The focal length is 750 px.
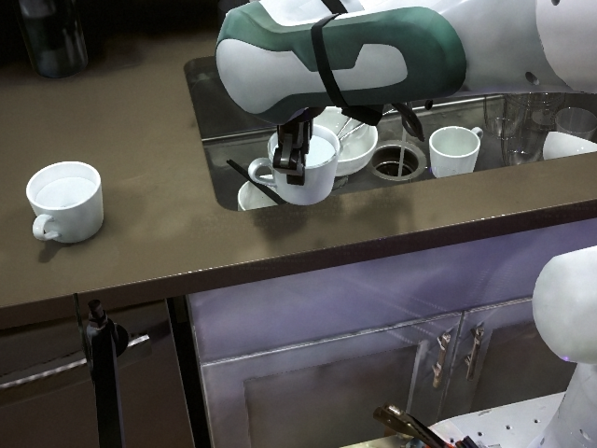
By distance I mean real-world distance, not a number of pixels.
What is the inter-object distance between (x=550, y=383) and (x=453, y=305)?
1.294 ft

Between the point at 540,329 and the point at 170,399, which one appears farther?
the point at 170,399

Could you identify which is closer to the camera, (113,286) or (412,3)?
(412,3)

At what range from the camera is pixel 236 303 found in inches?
40.20

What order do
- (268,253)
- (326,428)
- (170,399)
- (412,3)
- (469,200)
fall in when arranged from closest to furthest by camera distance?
(412,3)
(268,253)
(469,200)
(170,399)
(326,428)

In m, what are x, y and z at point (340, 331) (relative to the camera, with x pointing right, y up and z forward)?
(0.064, -0.161, 1.124)

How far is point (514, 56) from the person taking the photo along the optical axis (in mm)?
442

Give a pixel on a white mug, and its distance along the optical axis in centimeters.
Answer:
[54,198], 96.9 centimeters

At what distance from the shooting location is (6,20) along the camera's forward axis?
51.86 inches

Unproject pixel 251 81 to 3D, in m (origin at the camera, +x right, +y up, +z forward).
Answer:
(-0.037, 0.112, 0.591)

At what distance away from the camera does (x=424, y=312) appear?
1141mm

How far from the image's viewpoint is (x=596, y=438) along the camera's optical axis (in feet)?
2.489

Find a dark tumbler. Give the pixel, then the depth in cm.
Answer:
[53,32], 118.0 cm

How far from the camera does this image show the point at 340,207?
3.362ft

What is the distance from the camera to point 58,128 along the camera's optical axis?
1149 millimetres

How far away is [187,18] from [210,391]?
68.0cm

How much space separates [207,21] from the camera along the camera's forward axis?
1.375 meters

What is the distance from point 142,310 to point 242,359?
0.633 feet

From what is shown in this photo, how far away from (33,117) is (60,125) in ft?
0.167
